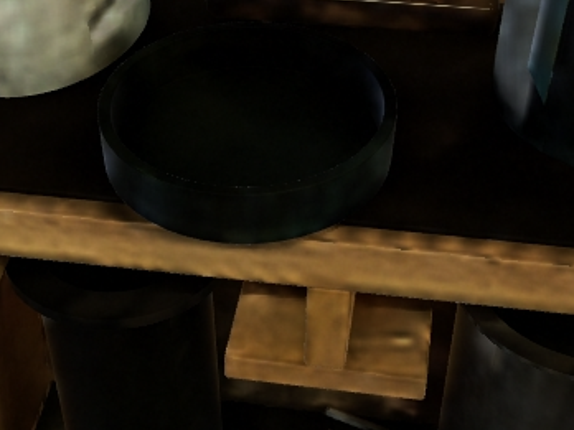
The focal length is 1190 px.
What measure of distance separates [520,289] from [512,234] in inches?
0.49

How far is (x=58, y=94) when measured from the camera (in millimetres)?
304

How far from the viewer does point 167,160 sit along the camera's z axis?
27.8cm

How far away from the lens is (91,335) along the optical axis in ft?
1.12

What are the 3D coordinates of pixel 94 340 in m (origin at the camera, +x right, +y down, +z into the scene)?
(-0.056, 0.036, 0.342)

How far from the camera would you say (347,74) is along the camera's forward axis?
0.30 meters

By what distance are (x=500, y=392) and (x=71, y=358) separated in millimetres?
125

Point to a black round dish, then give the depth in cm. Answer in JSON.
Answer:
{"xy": [200, 114], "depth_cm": 29.3}

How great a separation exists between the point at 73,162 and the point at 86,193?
0.041 ft

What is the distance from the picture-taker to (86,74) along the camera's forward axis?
30.5 cm

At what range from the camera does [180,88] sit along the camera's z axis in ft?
0.99

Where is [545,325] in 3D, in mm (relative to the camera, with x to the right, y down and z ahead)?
(83, 36, 389)

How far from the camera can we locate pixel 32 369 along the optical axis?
453mm

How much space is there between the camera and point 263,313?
12.06 inches

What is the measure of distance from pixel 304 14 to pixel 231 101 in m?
0.04
